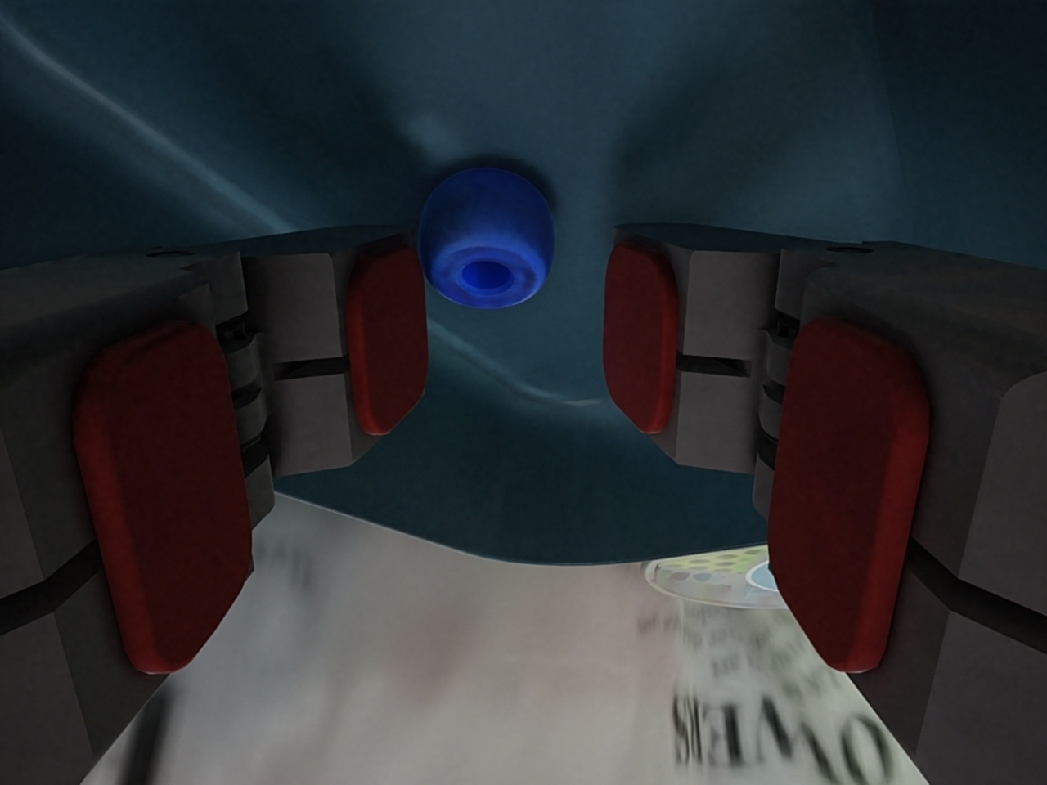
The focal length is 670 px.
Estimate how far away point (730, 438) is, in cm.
10.4
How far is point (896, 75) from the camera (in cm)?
11.3
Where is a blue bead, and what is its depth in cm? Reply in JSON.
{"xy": [498, 262], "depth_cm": 13.2}
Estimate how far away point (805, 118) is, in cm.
12.5
